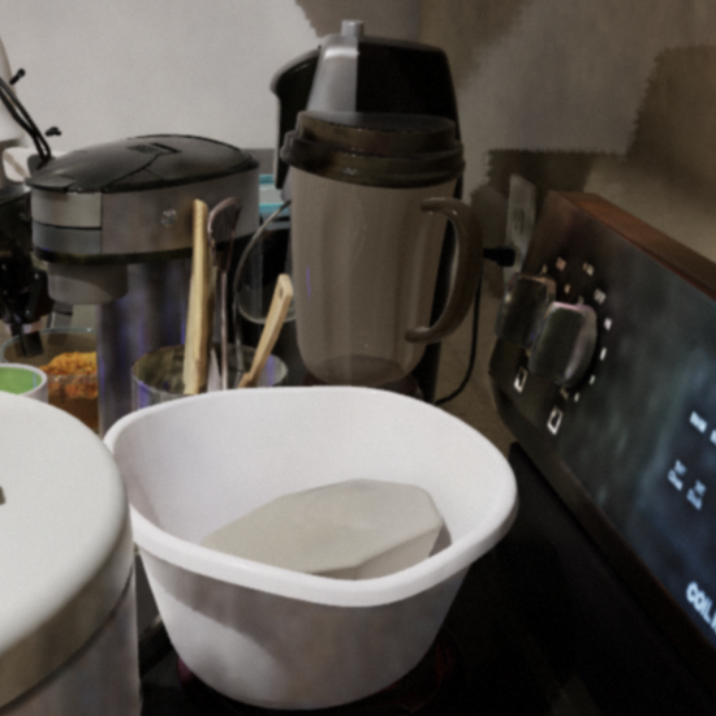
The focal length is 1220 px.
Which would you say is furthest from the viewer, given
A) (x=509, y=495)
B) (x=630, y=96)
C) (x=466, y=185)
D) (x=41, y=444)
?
(x=466, y=185)

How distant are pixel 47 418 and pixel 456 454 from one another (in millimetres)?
349

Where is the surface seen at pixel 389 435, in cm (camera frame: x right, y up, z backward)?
(2.3, -5.6, -87.8)

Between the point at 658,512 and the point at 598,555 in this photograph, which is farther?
the point at 598,555

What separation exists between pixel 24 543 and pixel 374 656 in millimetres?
315

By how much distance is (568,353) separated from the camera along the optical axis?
0.755m

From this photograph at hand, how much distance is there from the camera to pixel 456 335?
153.6cm

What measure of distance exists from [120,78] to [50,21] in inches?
4.51

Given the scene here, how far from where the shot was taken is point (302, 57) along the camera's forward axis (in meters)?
1.104

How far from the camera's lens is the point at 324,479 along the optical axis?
2.929 feet

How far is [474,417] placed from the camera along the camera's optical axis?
135.4 centimetres

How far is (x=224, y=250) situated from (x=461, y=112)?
1.846 ft

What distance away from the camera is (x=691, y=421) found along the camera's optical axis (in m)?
0.632

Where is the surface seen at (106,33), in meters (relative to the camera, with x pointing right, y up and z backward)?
(-0.335, 0.431, -1.618)

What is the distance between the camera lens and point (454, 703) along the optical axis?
2.529 feet

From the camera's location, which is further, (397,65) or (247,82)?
(247,82)

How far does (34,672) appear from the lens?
1.364 ft
